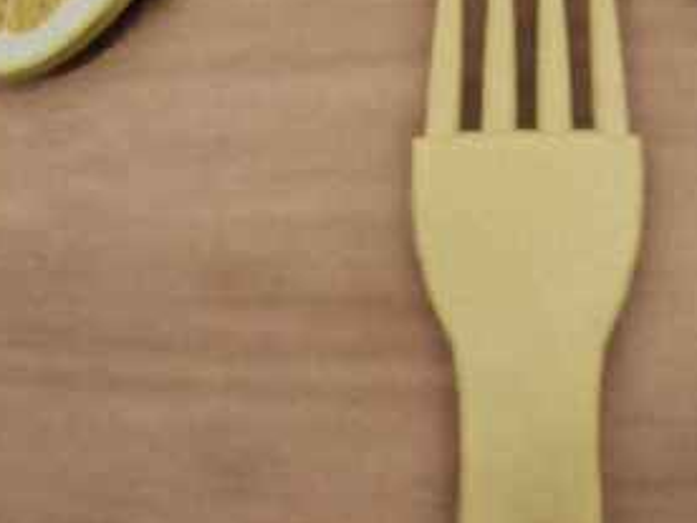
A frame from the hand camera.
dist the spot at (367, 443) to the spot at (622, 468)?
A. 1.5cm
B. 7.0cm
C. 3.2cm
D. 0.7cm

C

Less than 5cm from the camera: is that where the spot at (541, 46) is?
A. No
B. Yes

A

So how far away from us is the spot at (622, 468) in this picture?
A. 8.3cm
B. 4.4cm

A

